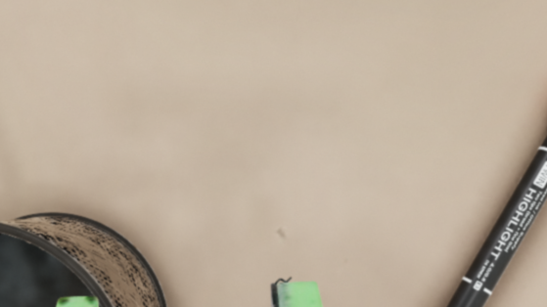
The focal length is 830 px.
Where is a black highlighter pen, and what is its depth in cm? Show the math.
Pixel: (479, 272)
Endpoints: (483, 243), (511, 259)
Apparent size = √((511 - 483)² + (259 - 243)²) = 32 px
Physical size ≈ 1.0 cm
Distance from the camera = focal length · physical size / apparent size = 830 · 1.0 / 32 = 25.9 cm
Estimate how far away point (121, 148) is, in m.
0.295
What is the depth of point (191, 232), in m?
0.293
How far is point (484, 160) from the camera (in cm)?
28.7
